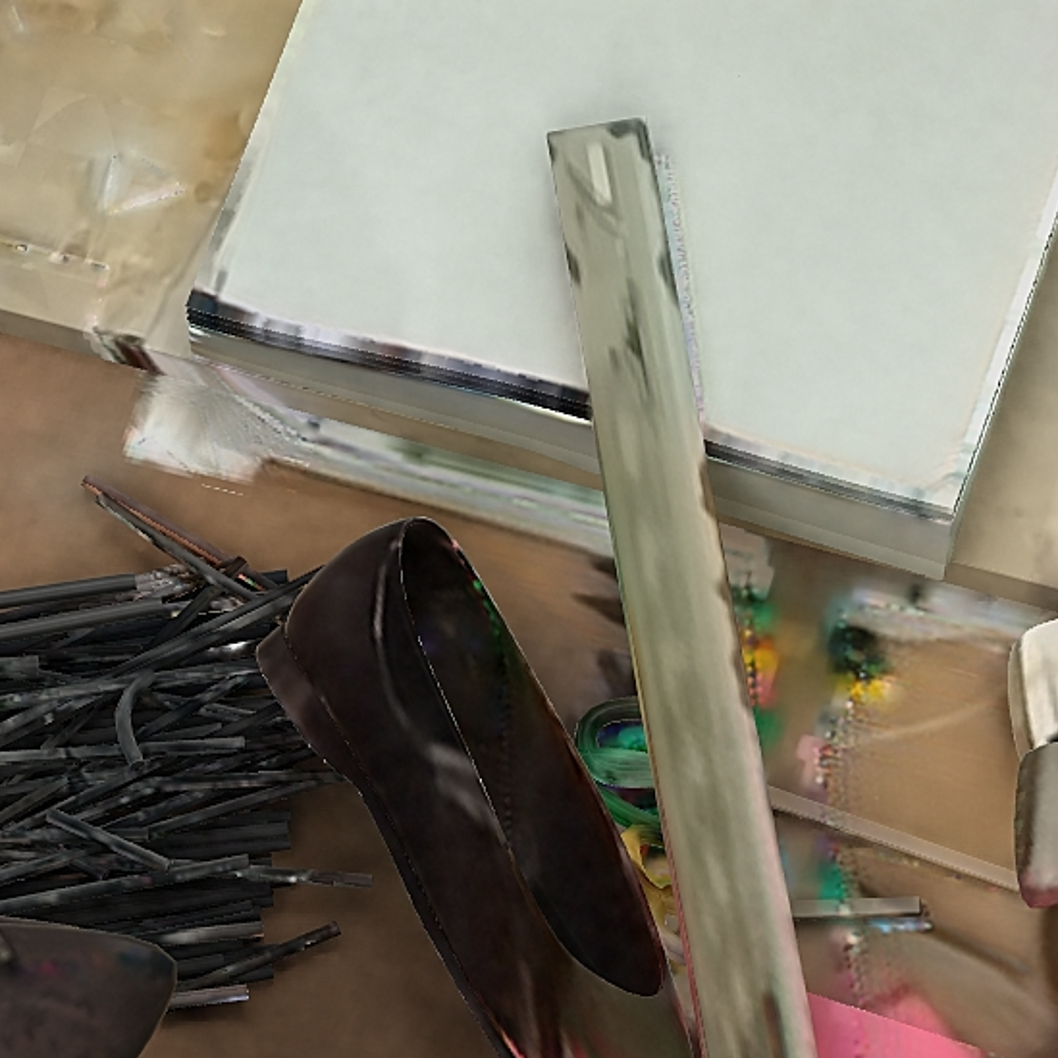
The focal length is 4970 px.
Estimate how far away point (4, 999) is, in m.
1.384
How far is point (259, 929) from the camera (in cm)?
158.5
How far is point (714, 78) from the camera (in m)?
1.671
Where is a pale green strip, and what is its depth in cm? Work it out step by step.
Location: (609, 297)
Opposite edges: (659, 816), (768, 797)
Size in the image = sqrt((768 - 659)**2 + (816 - 797)**2) = 111 px
True size ~ 3.5 cm
Distance = focal length * true size / size in the image = 4970 * 3.5 / 111 = 156.7 cm
